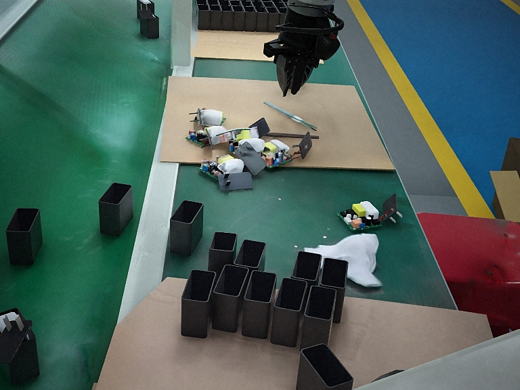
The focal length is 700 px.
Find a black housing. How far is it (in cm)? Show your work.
Pixel: (198, 293)
Edge pixels: (193, 337), (201, 270)
Span in the image = sqrt((201 - 193)^2 + (337 - 270)^2) = 67 px
Real span: about 7.3 cm
Depth = focal length * real span / span in the image = 700 * 7.3 / 67 = 76.3 cm
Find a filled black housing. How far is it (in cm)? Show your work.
Pixel: (21, 336)
Edge pixels: (12, 308), (21, 382)
Span in the image = sqrt((21 - 12)^2 + (382 - 308)^2) = 75 px
Real span: about 7.5 cm
Depth = focal length * real span / span in the image = 700 * 7.5 / 75 = 70.0 cm
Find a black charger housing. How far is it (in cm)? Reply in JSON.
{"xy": [189, 237], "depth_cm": 86.5}
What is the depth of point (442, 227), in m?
1.560
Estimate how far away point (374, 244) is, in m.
0.885
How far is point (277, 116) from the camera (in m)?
1.280
